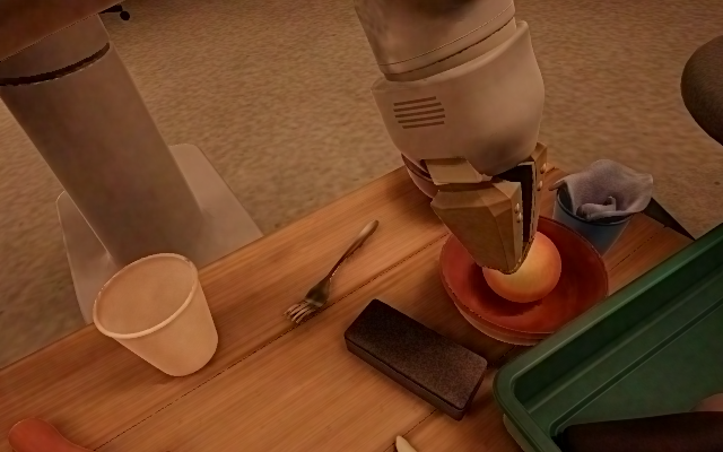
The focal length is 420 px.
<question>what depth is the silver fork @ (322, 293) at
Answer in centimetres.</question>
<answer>45.5 centimetres.</answer>
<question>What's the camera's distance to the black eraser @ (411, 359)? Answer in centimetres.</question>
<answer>36.4 centimetres.</answer>
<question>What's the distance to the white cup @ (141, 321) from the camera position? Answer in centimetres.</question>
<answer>40.4 centimetres.</answer>
